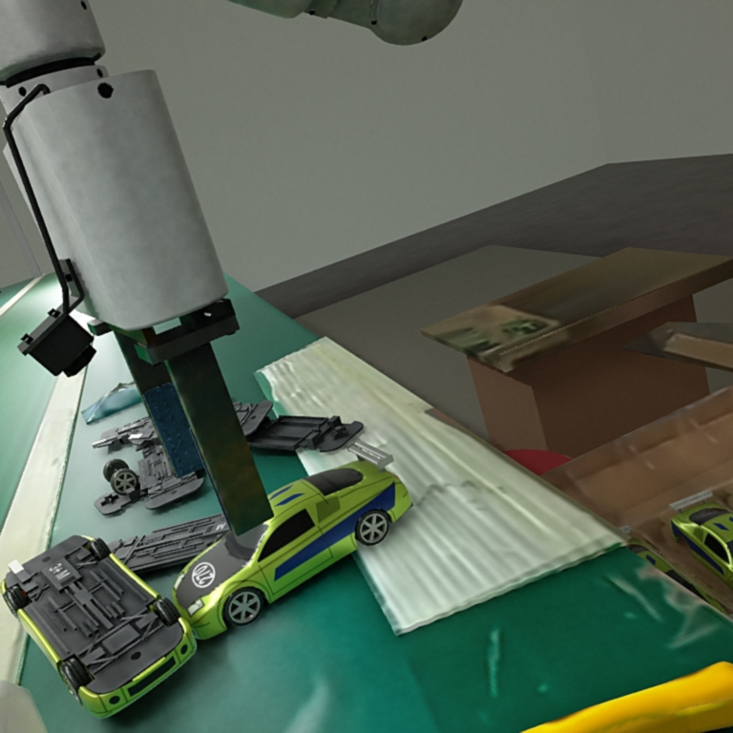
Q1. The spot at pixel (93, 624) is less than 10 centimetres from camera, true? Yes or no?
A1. No

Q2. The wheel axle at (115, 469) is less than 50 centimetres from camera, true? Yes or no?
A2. No

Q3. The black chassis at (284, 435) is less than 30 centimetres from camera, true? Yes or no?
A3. No

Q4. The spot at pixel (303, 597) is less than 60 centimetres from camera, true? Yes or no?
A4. Yes

